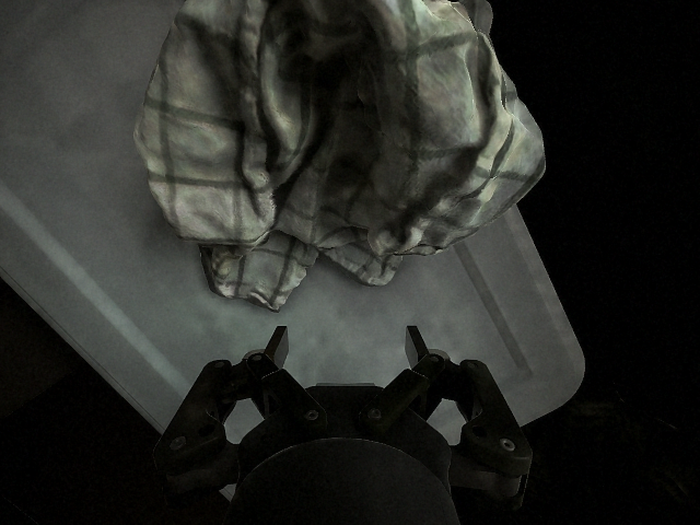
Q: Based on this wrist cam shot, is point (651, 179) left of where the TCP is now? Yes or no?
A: No
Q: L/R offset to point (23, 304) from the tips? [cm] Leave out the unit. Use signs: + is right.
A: -36.9
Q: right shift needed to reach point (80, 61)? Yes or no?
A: No
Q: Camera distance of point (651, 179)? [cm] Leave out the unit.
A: 32.0
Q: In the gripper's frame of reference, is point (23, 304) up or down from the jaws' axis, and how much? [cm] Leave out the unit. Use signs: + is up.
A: -2.7
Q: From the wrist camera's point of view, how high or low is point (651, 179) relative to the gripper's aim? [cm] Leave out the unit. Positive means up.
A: 10.9
